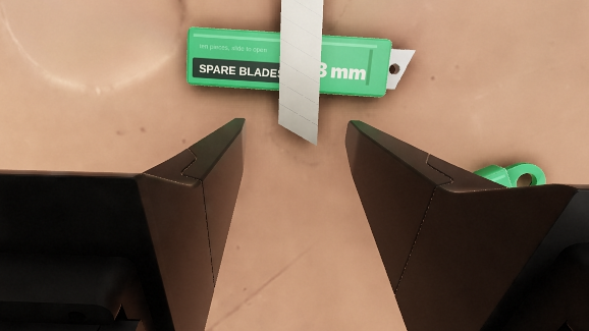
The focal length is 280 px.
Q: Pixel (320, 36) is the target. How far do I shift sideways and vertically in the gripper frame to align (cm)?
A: 1.1 centimetres right and 3.1 centimetres up
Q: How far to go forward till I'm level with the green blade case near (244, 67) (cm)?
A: 2.8 centimetres
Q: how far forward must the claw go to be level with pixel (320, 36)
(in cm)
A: 3.1 centimetres
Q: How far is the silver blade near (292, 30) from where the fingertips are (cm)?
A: 4.6 centimetres
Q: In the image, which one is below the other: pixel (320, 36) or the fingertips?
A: the fingertips
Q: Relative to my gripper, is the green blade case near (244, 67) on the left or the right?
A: left
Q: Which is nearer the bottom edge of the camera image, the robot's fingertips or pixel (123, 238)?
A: pixel (123, 238)
